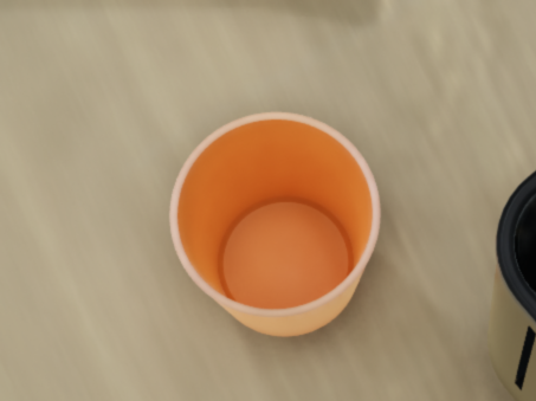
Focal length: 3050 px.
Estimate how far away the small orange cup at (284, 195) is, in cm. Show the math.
Physical span ≈ 4.1 cm
Edge pixels: (227, 310), (321, 123)
Apparent span = √((321 − 227)² + (310 − 123)²) = 209 px
Distance = focal length × physical span ÷ apparent span = 3050 × 4.1 ÷ 209 = 59.8 cm
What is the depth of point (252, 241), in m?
0.64
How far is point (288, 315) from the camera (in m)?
0.58
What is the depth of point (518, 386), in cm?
60.9
